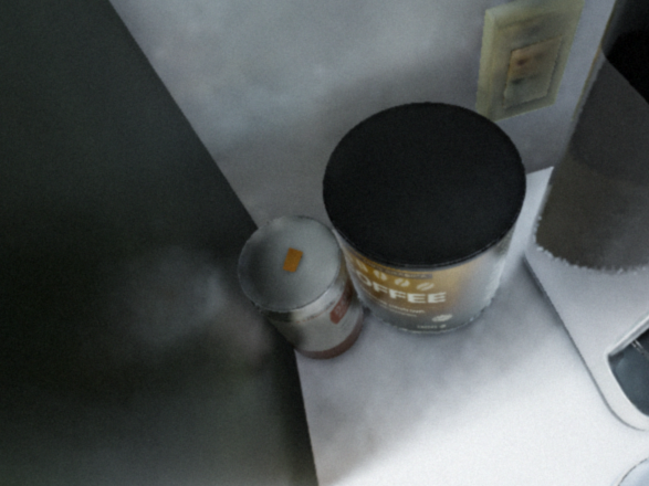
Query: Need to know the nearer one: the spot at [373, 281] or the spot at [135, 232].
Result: the spot at [135, 232]
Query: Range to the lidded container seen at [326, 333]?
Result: approximately 0.430 m
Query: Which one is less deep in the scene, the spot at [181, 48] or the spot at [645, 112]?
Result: the spot at [645, 112]
